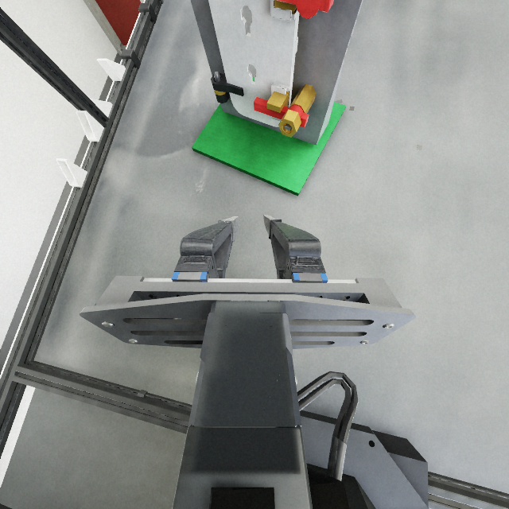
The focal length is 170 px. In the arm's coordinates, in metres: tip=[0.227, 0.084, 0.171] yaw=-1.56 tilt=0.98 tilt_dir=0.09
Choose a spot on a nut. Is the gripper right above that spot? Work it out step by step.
Nut: at (289, 118)
Where the gripper would land: (258, 242)
Error right in the image ~ 0.040 m
Error up in the image ~ 0.123 m
Image right, in the arm's axes = (cos(yaw), sin(yaw)) = (cos(-1.56), sin(-1.56)) = (0.011, -1.000)
Image up, in the arm's axes = (-sin(yaw), cos(yaw)) = (1.000, 0.011)
Move = error right * image right + error up * image up = 0.040 * (0.011, -1.000) + 0.123 * (1.000, 0.011) = (0.123, -0.039) m
Goal = tip + move = (0.227, 0.084) + (0.123, -0.039) = (0.350, 0.045) m
Distance to move = sqrt(0.123**2 + (-0.039)**2) = 0.129 m
Lined up (within 0.02 m)? 0.129 >= 0.02, so no
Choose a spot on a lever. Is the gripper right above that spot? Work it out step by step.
Lever: at (260, 106)
Where the gripper would land: (258, 242)
Error right in the image ~ 0.008 m
Error up in the image ~ 0.151 m
Image right, in the arm's axes = (cos(yaw), sin(yaw)) = (cos(-1.56), sin(-1.56)) = (0.011, -1.000)
Image up, in the arm's axes = (-sin(yaw), cos(yaw)) = (1.000, 0.011)
Move = error right * image right + error up * image up = 0.008 * (0.011, -1.000) + 0.151 * (1.000, 0.011) = (0.151, -0.006) m
Goal = tip + move = (0.227, 0.084) + (0.151, -0.006) = (0.378, 0.078) m
Distance to move = sqrt(0.151**2 + (-0.006)**2) = 0.151 m
Lined up (within 0.02 m)? 0.151 >= 0.02, so no
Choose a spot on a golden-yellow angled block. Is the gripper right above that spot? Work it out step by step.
Golden-yellow angled block: at (278, 98)
Where the gripper would land: (258, 242)
Error right in the image ~ 0.030 m
Error up in the image ~ 0.148 m
Image right, in the arm's axes = (cos(yaw), sin(yaw)) = (cos(-1.56), sin(-1.56)) = (0.011, -1.000)
Image up, in the arm's axes = (-sin(yaw), cos(yaw)) = (1.000, 0.011)
Move = error right * image right + error up * image up = 0.030 * (0.011, -1.000) + 0.148 * (1.000, 0.011) = (0.148, -0.028) m
Goal = tip + move = (0.227, 0.084) + (0.148, -0.028) = (0.375, 0.056) m
Distance to move = sqrt(0.148**2 + (-0.028)**2) = 0.151 m
Lined up (within 0.02 m)? 0.151 >= 0.02, so no
